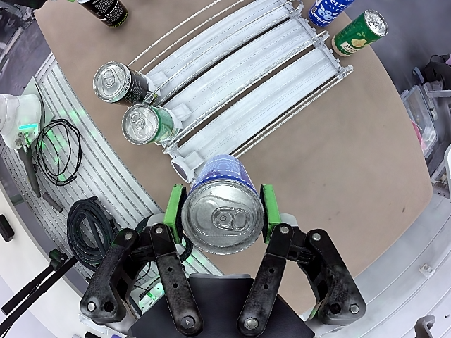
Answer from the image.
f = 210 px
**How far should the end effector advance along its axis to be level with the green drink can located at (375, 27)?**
0.195 meters

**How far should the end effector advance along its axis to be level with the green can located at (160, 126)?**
0.118 meters

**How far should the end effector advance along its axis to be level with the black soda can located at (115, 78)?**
0.137 meters

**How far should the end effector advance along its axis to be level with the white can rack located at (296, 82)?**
0.267 meters

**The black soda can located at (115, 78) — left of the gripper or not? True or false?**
True

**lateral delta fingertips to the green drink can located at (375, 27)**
0.242 meters right

